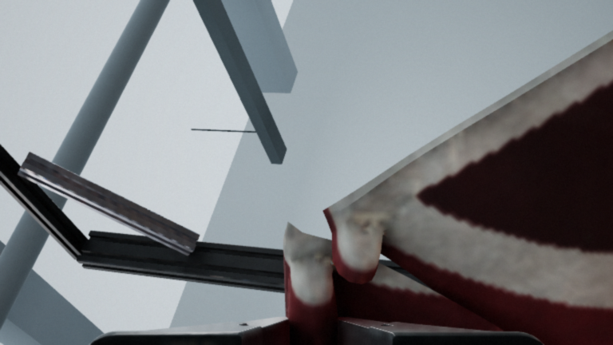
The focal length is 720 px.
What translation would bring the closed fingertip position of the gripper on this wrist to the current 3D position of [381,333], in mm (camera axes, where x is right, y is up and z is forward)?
(12, 13, -65)

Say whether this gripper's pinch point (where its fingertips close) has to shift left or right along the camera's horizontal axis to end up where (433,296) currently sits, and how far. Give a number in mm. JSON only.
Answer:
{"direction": "right", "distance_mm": 29}

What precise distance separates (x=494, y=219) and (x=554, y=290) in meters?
0.021

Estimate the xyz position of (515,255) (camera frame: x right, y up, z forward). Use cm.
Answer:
(4.8, -1.9, 16.5)

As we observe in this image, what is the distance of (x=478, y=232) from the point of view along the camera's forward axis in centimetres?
16.6

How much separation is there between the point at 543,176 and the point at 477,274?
0.098 ft

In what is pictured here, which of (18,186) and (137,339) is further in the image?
(18,186)

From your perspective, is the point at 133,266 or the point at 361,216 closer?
the point at 361,216

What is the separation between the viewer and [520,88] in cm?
15.2

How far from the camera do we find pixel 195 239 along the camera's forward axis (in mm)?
754

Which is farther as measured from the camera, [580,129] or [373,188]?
[373,188]

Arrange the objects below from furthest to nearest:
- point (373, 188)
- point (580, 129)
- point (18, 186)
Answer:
point (18, 186) → point (373, 188) → point (580, 129)

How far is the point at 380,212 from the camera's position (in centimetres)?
17.3

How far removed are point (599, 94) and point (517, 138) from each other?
1.9 centimetres

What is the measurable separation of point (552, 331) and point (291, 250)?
0.065 m

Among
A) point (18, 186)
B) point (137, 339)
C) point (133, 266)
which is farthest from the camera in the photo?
point (133, 266)

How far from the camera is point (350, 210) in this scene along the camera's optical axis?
17.3 centimetres

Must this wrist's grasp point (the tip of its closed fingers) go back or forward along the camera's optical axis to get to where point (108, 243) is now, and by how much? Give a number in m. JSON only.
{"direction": "forward", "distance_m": 0.601}

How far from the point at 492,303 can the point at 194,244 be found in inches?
23.71

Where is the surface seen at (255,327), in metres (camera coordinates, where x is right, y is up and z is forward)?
(-0.010, -0.030, 0.141)

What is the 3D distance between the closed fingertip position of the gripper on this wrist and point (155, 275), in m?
0.602

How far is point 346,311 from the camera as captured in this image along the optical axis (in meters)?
0.196

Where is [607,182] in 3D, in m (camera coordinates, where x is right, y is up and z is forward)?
(0.063, -0.002, 0.150)

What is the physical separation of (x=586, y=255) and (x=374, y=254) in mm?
47

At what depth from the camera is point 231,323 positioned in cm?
15.7

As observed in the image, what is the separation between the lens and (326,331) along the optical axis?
18.1 cm

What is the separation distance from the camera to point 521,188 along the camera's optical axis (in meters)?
0.158
